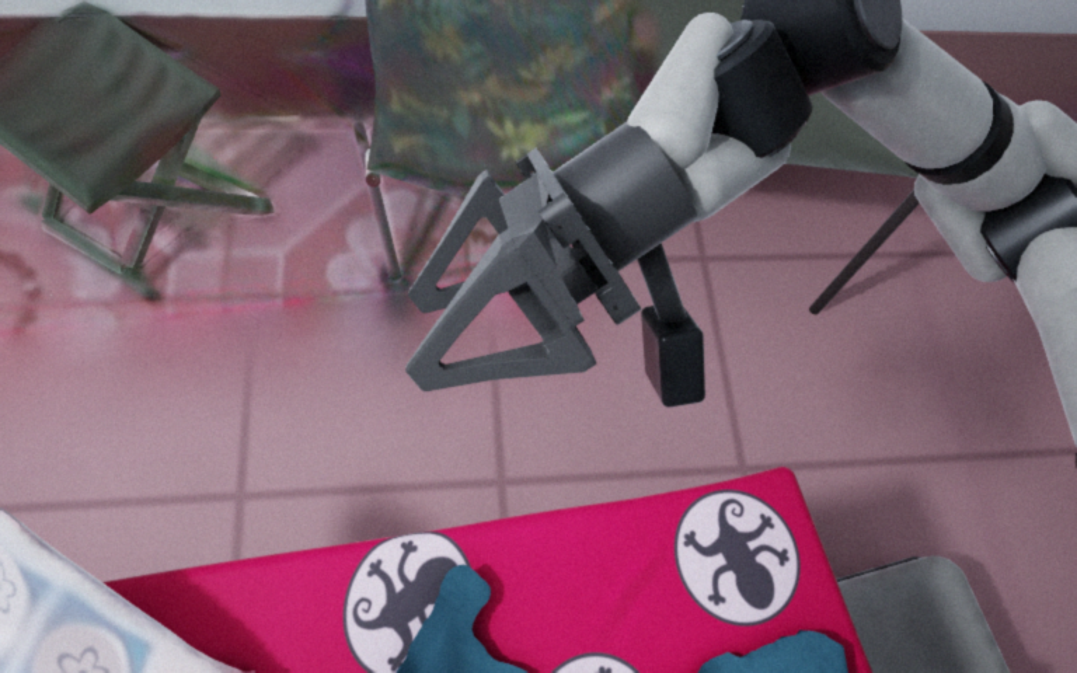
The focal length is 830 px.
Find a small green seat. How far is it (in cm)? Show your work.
Pixel: (76, 129)
Opposite edges: (36, 172), (218, 88)
Apparent size = sqrt((218 - 36)**2 + (172 - 88)**2) = 200 px
Actual size ~ 27.2 cm
Distance = focal length * actual size / apparent size = 830 * 27.2 / 200 = 112.9 cm
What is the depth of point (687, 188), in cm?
38.0
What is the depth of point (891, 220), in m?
1.242
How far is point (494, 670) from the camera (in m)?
0.690
